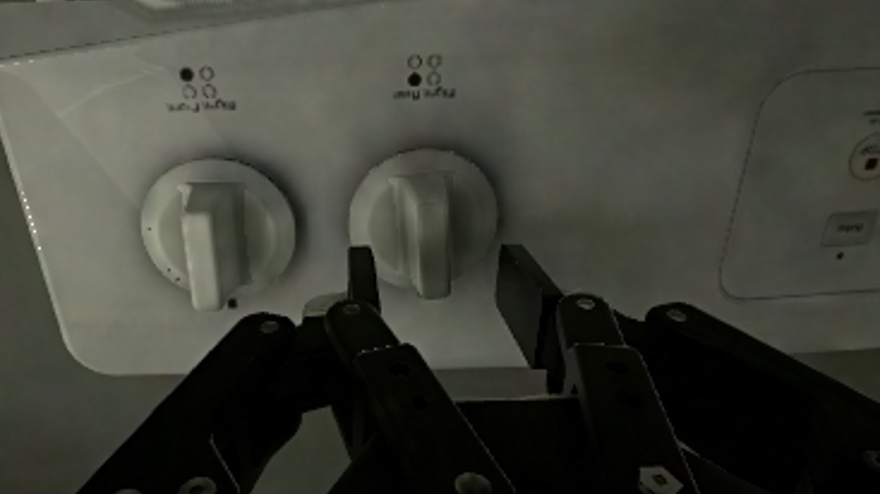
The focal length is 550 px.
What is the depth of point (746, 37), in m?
0.18
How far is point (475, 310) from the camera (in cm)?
22.0
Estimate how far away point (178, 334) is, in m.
0.22
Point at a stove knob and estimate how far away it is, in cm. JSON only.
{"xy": [432, 241], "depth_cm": 17.1}
